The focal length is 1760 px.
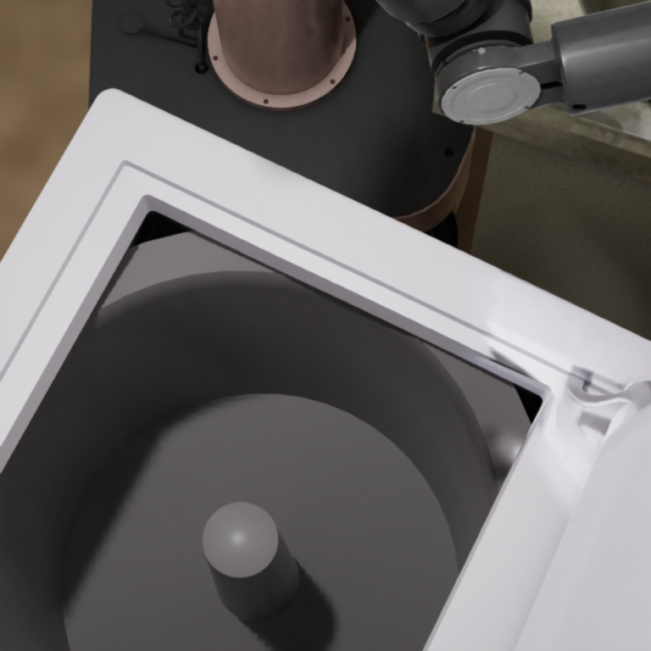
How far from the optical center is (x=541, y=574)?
147.3cm

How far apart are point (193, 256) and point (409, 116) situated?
689mm

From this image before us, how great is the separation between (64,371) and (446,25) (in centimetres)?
60.7

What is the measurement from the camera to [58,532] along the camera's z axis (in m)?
1.894

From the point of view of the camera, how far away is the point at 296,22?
2.036 m

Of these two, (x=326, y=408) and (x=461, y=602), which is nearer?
(x=461, y=602)

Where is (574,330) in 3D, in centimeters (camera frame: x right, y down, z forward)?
(21.6, 0.4, 152.2)

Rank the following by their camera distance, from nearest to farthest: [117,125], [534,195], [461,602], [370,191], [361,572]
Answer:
[461,602] → [117,125] → [534,195] → [361,572] → [370,191]

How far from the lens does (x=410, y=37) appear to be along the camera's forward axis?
7.419ft

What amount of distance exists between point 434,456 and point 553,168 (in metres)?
0.336

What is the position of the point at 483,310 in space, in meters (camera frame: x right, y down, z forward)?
(0.138, -0.013, 1.529)

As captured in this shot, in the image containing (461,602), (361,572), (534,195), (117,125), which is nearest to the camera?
(461,602)

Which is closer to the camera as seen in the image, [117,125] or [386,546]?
[117,125]

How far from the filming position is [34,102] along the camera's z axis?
8.225 feet

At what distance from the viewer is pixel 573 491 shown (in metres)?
1.491

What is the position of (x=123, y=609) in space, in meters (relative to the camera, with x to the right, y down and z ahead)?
(-0.223, 0.312, 1.935)

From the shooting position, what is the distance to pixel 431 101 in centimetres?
223.7

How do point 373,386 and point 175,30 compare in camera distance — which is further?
point 175,30

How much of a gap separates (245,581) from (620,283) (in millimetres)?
586

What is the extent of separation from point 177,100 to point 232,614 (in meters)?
0.705

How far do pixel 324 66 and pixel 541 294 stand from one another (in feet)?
2.479

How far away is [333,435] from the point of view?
6.520 ft

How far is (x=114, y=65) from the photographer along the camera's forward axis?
2259 millimetres
